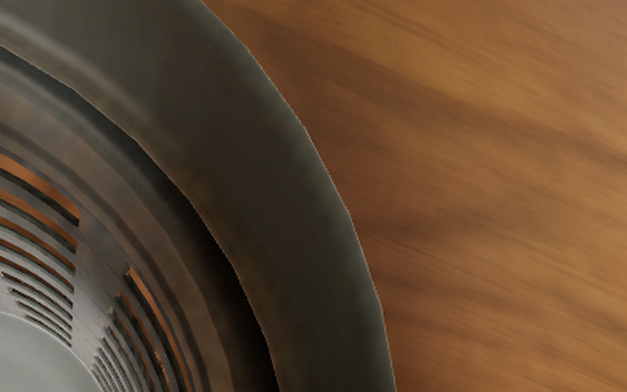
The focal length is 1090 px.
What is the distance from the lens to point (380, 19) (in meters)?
0.41

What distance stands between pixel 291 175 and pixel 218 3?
0.30 m

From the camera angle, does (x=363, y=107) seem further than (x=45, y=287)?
Yes

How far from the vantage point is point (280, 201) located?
116mm

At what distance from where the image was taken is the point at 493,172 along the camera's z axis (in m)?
0.41

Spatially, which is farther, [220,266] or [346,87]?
[346,87]

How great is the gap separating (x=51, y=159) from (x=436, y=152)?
283 mm

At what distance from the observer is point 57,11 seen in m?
0.12

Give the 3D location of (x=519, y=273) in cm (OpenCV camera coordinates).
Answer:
(7.8, 3.0, 40.8)

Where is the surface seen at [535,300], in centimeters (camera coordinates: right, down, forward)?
(8.4, 4.0, 40.8)

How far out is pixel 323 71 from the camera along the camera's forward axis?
1.344 feet

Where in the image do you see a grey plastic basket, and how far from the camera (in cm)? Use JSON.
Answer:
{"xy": [11, 39], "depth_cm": 11.6}

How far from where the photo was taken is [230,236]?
11.5 cm

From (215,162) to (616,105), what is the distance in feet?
1.10

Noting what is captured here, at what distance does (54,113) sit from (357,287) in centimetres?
3.9

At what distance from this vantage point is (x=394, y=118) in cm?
41.1

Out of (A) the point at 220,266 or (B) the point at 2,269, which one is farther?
(B) the point at 2,269

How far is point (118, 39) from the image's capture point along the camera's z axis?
0.380 feet
